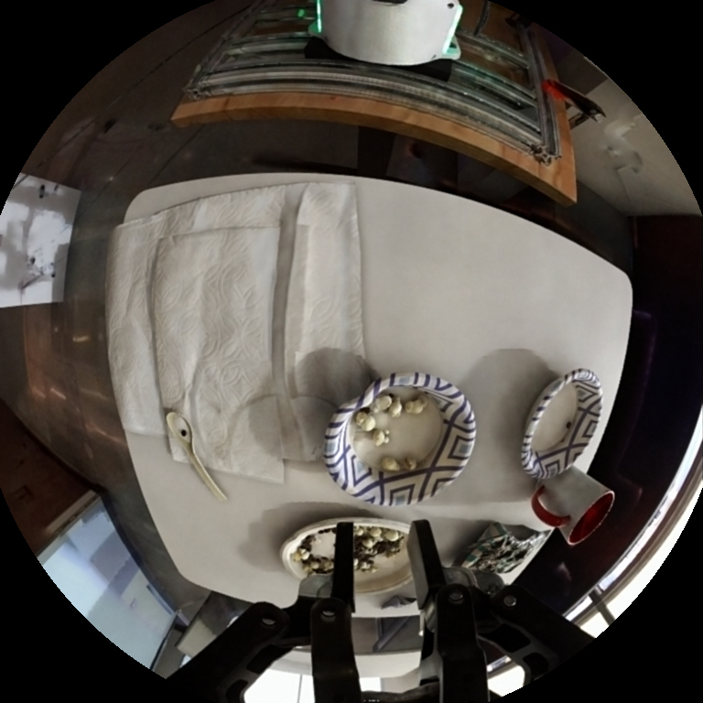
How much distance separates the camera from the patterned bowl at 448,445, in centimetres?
roughly 25.2 cm
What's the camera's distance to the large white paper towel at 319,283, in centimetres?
roughly 23.3 cm
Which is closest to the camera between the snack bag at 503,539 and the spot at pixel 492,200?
the snack bag at 503,539
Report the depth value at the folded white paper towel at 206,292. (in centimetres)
roughly 23.5 cm
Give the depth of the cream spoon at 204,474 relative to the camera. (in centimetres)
roughly 26.7 cm
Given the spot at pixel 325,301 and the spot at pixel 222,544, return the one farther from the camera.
the spot at pixel 222,544
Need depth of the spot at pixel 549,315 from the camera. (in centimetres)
roughly 24.2 cm
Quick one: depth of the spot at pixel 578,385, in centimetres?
roughly 24.9 cm
